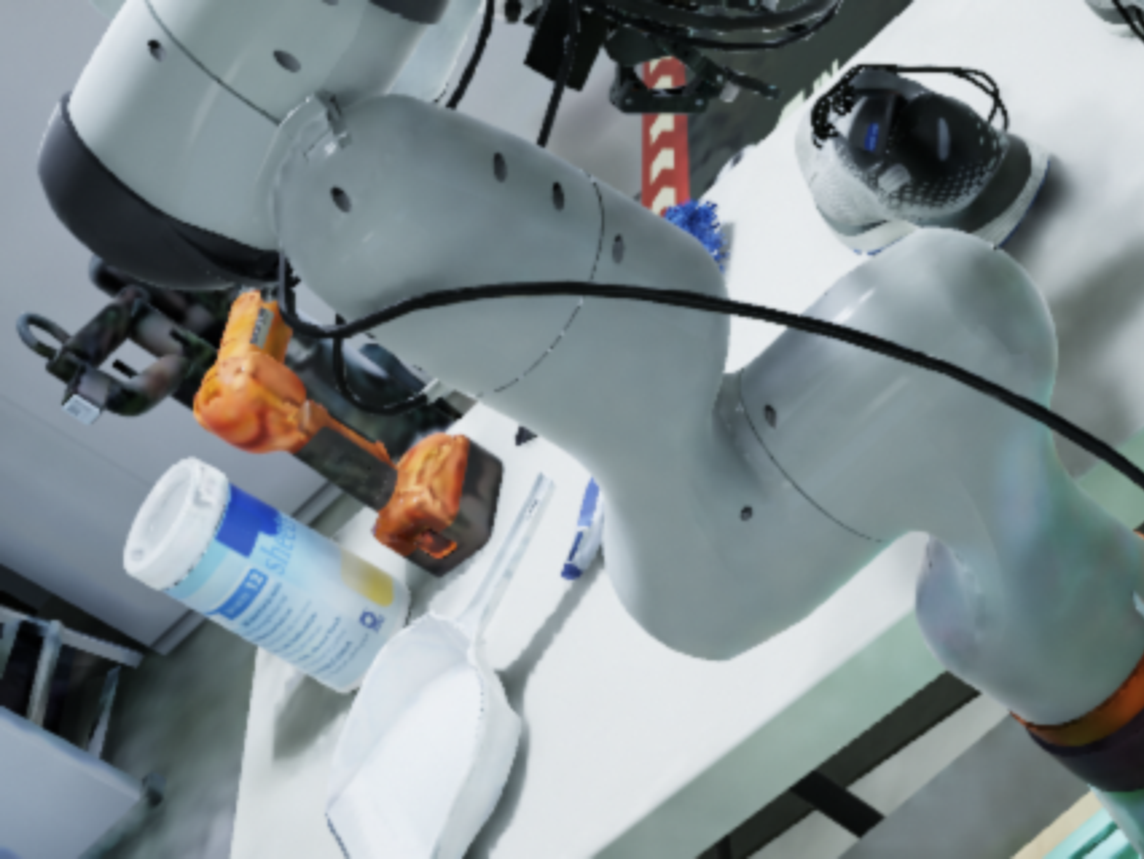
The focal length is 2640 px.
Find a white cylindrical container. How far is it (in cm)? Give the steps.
Pixel: (347, 616)
Opposite edges: (261, 649), (325, 537)
Size in pixels = √((325 - 261)² + (649 - 537)²) = 129 px
Actual size ≈ 10.3 cm
Distance from the camera = focal length · actual size / size in pixels = 2640 · 10.3 / 129 = 210.8 cm
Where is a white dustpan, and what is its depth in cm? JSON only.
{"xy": [449, 744], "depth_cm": 195.9}
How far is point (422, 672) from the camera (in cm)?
202.9
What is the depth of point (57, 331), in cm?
212.3
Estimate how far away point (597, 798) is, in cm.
176.2
